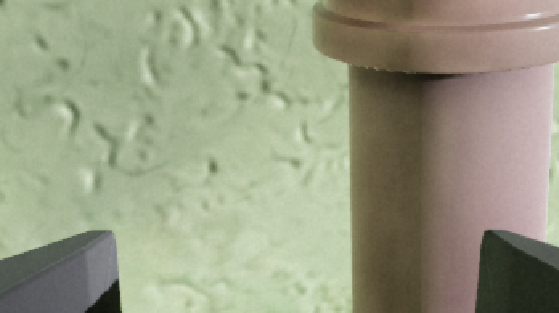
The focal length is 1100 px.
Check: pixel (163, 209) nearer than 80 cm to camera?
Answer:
yes
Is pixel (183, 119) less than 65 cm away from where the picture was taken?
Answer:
yes
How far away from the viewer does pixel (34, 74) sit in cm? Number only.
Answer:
32.6
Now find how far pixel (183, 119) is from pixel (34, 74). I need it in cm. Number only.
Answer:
5.0
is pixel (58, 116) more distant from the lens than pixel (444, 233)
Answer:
yes
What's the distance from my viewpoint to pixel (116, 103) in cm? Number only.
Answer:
34.0
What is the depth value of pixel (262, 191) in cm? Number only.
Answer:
37.3
